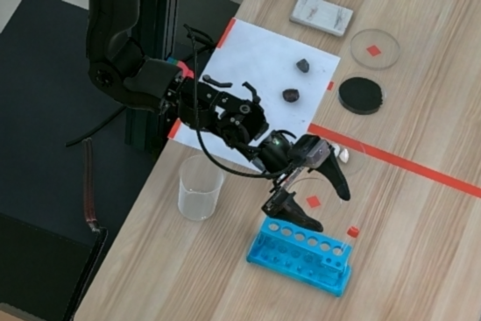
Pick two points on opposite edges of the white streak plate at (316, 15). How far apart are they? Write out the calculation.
Real size ≈ 10.3 cm
Endpoints: (294, 7), (347, 24)
Size in pixels = √((347 − 294)² + (24 − 7)²) = 56 px
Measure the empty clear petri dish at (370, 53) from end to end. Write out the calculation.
Real size ≈ 9.8 cm
Endpoints: (348, 49), (400, 49)
Size in pixels = 400 − 348 = 52 px
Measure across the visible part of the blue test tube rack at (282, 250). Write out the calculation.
Real size ≈ 16.6 cm
Endpoints: (255, 237), (350, 273)
Size in pixels = √((350 − 255)² + (273 − 237)²) = 102 px
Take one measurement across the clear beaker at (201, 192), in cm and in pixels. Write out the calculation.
Real size ≈ 11.0 cm
Endpoints: (201, 220), (202, 155)
Size in pixels = √((202 − 201)² + (220 − 155)²) = 65 px
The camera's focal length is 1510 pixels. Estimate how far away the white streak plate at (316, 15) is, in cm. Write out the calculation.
Distance from the camera = focal length × real size ÷ size in pixels = 1510 × 10.3 ÷ 56 = 277.7 cm
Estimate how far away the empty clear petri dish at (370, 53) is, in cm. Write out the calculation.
Distance from the camera = focal length × real size ÷ size in pixels = 1510 × 9.8 ÷ 52 = 284.6 cm
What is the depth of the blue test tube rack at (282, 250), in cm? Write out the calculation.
Distance from the camera = focal length × real size ÷ size in pixels = 1510 × 16.6 ÷ 102 = 245.7 cm
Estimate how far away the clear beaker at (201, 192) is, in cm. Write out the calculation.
Distance from the camera = focal length × real size ÷ size in pixels = 1510 × 11.0 ÷ 65 = 255.5 cm
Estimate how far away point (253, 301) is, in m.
2.451
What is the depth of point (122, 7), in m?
2.224
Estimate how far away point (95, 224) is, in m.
2.715
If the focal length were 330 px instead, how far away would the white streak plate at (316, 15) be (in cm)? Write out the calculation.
Distance from the camera = focal length × real size ÷ size in pixels = 330 × 10.3 ÷ 56 = 60.7 cm
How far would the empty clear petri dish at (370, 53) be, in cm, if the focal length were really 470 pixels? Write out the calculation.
Distance from the camera = focal length × real size ÷ size in pixels = 470 × 9.8 ÷ 52 = 88.6 cm
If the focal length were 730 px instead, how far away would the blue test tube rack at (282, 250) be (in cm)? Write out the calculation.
Distance from the camera = focal length × real size ÷ size in pixels = 730 × 16.6 ÷ 102 = 118.8 cm
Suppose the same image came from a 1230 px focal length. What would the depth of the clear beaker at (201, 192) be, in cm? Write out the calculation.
Distance from the camera = focal length × real size ÷ size in pixels = 1230 × 11.0 ÷ 65 = 208.2 cm
